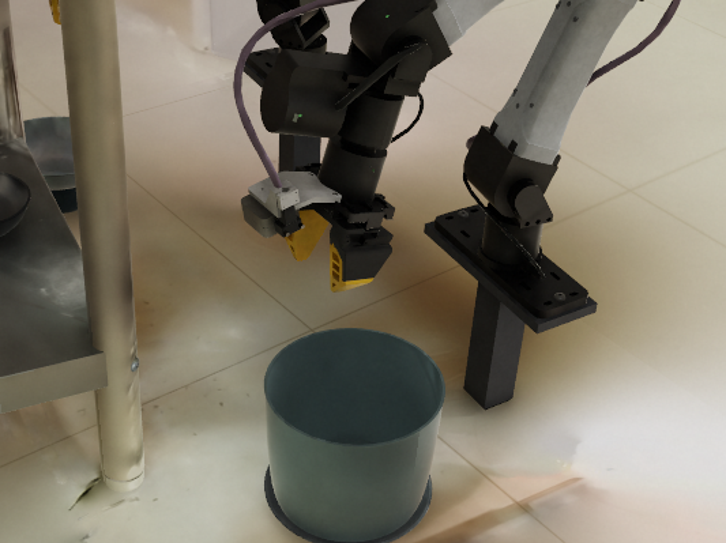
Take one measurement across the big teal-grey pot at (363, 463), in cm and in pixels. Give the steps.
Actual size ≈ 16.5 cm
Opposite edges: (266, 434), (437, 434)
Size in the image = 437 - 266 = 171 px
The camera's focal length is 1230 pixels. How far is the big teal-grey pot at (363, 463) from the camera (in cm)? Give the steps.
Distance = focal length * actual size / size in the image = 1230 * 16.5 / 171 = 118.7 cm
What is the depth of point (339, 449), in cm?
114.6
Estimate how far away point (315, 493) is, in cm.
119.0
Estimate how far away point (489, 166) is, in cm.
125.0
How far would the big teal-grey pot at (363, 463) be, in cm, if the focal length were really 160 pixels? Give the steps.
Distance = focal length * actual size / size in the image = 160 * 16.5 / 171 = 15.4 cm
